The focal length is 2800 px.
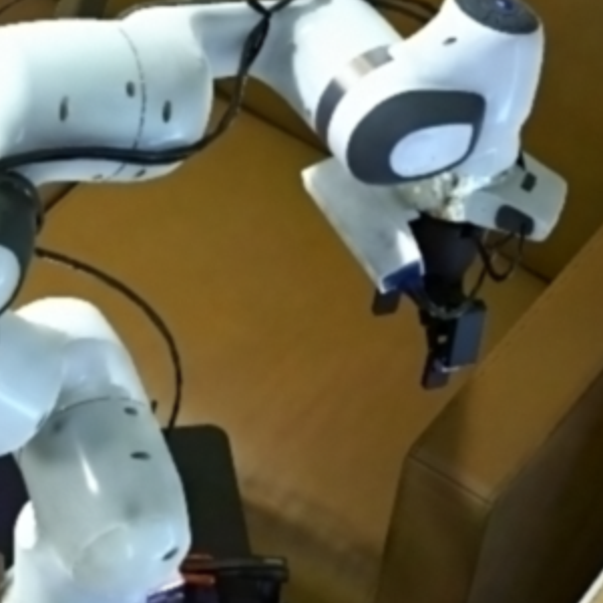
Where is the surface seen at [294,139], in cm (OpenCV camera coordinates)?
(-0.8, -19.4, 335.9)

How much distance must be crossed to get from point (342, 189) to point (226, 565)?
48.7cm

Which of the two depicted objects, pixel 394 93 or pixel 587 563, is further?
pixel 587 563

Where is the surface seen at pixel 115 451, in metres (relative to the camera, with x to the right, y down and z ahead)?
(-0.137, 0.110, 2.060)

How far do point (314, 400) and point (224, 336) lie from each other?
13.0 cm

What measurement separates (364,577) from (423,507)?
8.79 inches

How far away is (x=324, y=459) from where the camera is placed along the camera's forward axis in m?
3.011

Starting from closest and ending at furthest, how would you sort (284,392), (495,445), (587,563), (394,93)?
(394,93) → (495,445) → (284,392) → (587,563)

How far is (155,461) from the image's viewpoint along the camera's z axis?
2.070 metres

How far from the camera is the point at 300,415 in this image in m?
3.043

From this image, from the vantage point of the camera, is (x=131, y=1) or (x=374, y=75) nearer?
(x=374, y=75)

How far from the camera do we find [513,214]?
2.145m

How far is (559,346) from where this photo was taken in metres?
2.821

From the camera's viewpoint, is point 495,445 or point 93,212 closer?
point 495,445

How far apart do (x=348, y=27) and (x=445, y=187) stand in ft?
0.495

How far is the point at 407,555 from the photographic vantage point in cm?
282.1

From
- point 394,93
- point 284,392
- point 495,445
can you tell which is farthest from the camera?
point 284,392

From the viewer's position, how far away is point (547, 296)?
2.864 meters

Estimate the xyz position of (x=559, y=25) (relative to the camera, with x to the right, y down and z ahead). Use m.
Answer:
(0.279, -0.299, 3.037)

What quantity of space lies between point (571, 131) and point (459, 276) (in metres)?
0.915

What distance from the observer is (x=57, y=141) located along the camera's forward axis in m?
1.848

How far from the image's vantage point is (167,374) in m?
3.061

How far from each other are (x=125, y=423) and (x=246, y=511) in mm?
923
